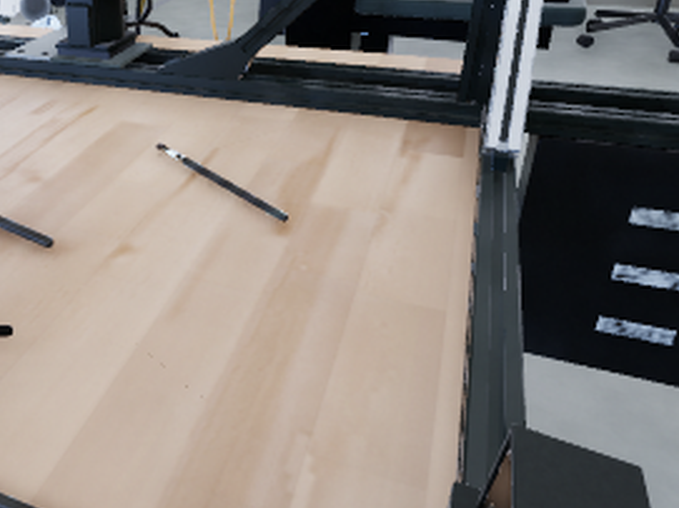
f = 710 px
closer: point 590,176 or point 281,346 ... Point 281,346.
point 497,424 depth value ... 0.305 m.
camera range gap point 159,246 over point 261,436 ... 0.110 m.
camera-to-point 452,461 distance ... 0.307 m.
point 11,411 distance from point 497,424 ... 0.192 m.
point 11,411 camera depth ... 0.284 m.
